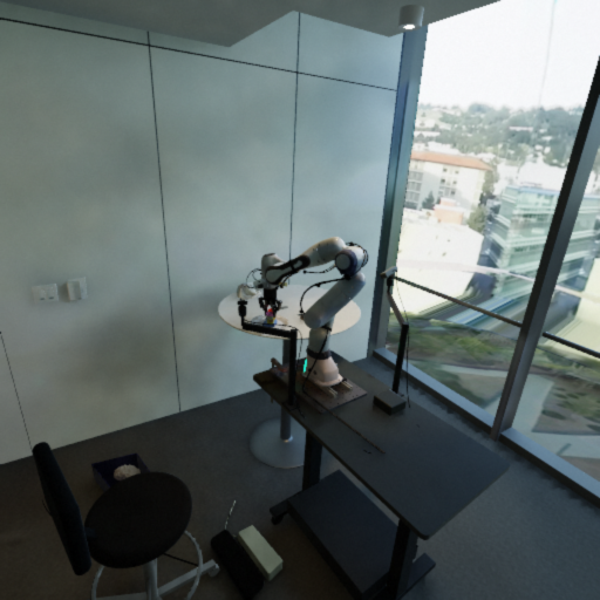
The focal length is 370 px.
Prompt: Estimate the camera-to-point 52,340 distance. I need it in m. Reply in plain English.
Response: About 2.37 m.

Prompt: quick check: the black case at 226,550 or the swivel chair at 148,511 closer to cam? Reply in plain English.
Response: Should be the swivel chair.

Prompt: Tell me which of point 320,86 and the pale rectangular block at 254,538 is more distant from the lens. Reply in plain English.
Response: Point 320,86 is the more distant one.

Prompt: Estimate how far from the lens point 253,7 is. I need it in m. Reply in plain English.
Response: I'd say 1.69 m.

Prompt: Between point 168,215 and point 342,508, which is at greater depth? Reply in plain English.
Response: The more distant is point 168,215.

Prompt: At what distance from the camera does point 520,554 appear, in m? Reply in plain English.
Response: Roughly 2.06 m.

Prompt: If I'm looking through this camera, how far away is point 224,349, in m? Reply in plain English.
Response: Depth: 3.06 m.

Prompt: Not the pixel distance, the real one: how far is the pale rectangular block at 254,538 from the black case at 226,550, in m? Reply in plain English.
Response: ~0.15 m

